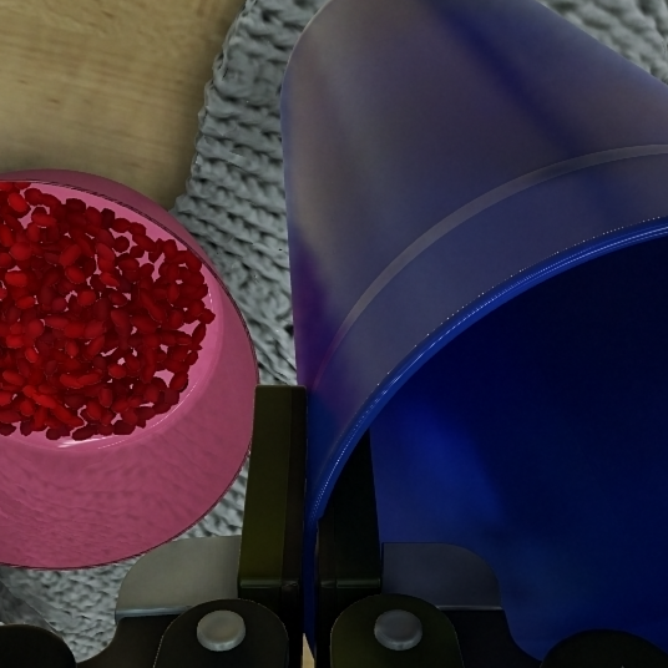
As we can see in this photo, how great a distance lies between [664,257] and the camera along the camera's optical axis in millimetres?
212

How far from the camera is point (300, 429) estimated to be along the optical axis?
134 mm

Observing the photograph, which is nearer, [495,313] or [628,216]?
[628,216]

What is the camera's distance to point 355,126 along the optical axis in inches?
6.86

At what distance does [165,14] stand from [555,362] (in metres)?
0.15

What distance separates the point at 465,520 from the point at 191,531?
20.1 cm

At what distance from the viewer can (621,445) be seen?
0.20 metres

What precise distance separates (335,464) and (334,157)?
70 mm

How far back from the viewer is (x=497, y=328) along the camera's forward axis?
0.24 metres

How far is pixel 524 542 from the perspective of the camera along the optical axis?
0.19 m

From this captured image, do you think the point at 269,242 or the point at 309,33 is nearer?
the point at 309,33

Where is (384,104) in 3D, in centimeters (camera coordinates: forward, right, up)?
(17.2, 0.8, 3.5)

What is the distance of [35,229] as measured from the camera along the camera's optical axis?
32.1 cm

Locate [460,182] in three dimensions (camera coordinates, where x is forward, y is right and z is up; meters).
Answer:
(0.136, 0.015, 0.018)

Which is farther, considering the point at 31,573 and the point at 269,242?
the point at 31,573

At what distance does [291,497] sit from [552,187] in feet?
0.14

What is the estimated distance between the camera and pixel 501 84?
0.16 meters
